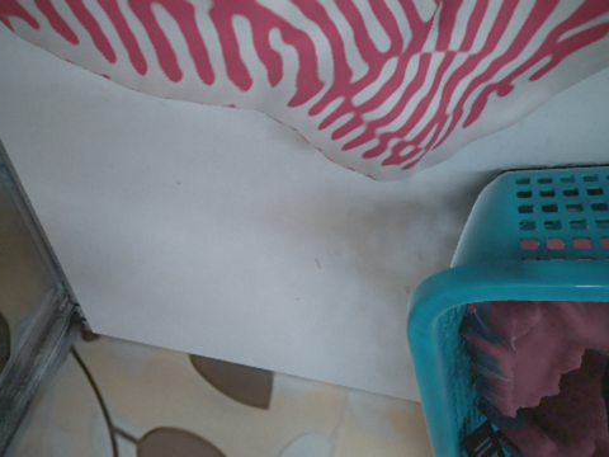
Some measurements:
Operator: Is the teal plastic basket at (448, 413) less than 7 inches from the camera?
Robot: No
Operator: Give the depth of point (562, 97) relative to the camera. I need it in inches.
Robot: Point (562, 97) sits about 10.5 inches away.
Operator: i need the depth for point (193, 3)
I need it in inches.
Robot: Somewhere near 6.0 inches.
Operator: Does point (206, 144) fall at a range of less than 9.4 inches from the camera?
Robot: No
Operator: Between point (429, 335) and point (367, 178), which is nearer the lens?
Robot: Point (429, 335).
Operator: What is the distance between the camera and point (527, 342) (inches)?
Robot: Close to 13.4 inches.
